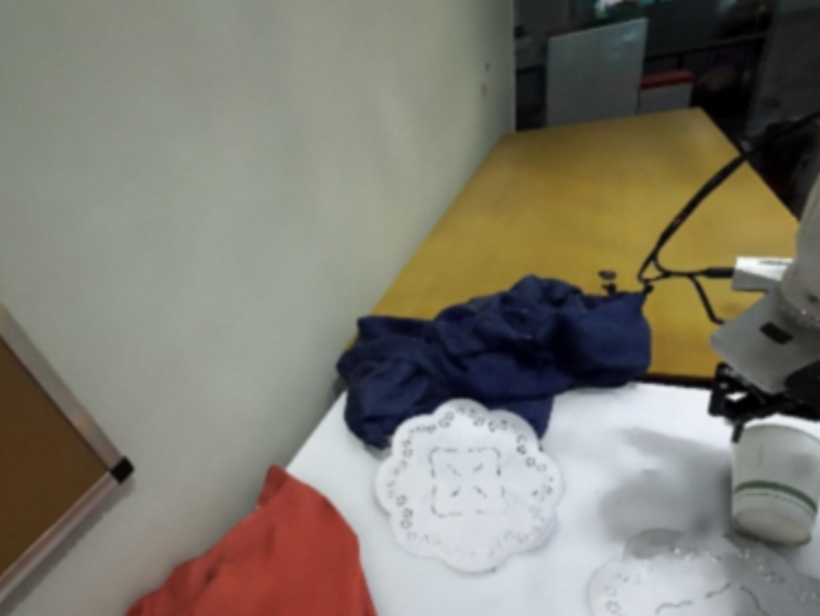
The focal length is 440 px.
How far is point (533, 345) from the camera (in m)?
0.71
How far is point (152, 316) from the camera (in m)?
0.53
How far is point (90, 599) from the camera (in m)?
0.48
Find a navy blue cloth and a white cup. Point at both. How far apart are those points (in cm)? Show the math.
Navy blue cloth: pixel (419, 362), depth ≈ 75.0 cm
White cup: pixel (766, 485), depth ≈ 46.5 cm
Difference in the image plane ≈ 36.2 cm
Depth difference = 75.0 - 46.5 = 28.5 cm
Distance = √(difference in the image plane² + depth difference²) = √(36.2² + 28.5²) = 46.1 cm
